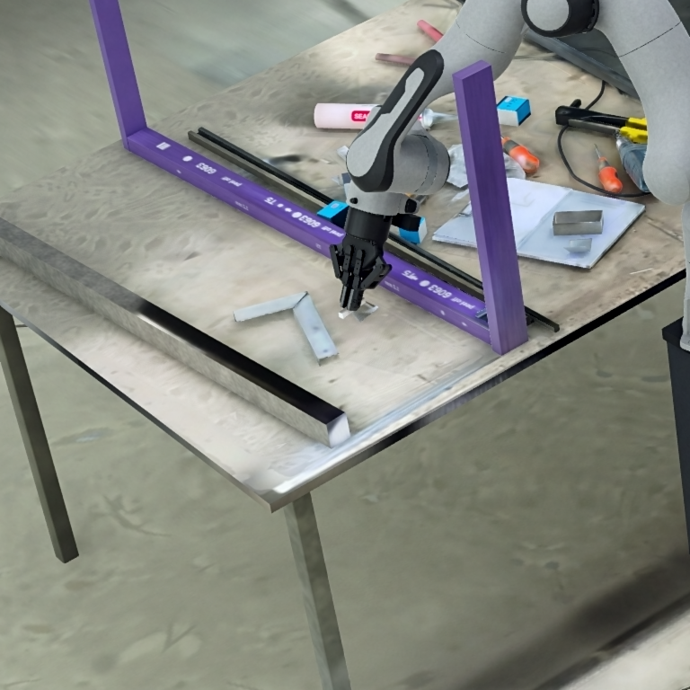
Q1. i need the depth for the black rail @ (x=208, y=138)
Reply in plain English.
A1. Somewhere near 5.02 m.

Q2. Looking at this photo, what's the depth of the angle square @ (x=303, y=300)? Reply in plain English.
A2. It's 4.48 m away.

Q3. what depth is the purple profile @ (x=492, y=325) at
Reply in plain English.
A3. 4.25 m or so.

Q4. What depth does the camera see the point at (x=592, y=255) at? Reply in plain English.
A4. Its depth is about 4.46 m.

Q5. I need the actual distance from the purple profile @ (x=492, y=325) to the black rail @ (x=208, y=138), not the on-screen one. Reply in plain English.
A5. That's roughly 0.99 m.

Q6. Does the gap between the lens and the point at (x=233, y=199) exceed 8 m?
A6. no

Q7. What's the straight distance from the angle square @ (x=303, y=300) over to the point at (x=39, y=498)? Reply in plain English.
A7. Close to 1.01 m.

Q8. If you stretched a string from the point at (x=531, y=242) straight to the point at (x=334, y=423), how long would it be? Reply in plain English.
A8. I'd say 0.61 m.

